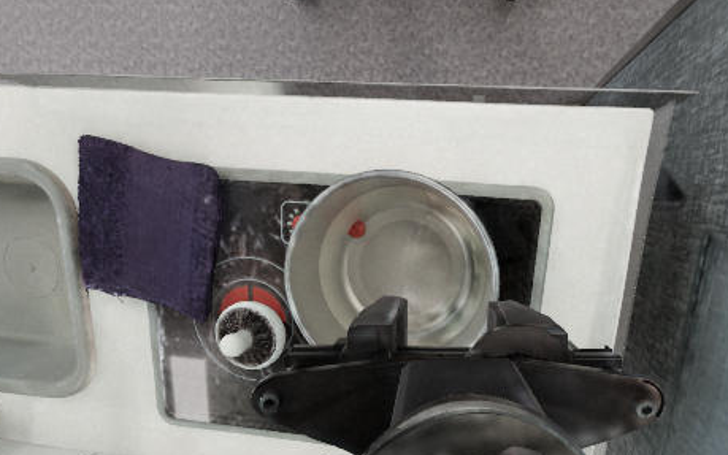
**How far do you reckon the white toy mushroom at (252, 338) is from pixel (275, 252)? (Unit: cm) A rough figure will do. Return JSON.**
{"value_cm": 6}

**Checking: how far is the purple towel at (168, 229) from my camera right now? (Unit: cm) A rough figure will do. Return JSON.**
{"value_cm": 29}

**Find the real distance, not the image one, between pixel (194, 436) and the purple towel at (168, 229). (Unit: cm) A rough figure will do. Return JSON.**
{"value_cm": 16}

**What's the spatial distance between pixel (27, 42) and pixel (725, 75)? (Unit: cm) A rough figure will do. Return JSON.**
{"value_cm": 138}

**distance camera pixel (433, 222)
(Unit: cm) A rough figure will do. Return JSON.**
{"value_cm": 25}

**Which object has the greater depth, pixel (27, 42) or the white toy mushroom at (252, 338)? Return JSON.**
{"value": "pixel (27, 42)"}

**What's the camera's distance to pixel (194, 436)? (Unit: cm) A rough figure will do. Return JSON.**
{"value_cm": 32}

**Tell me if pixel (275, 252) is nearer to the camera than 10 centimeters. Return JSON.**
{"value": false}

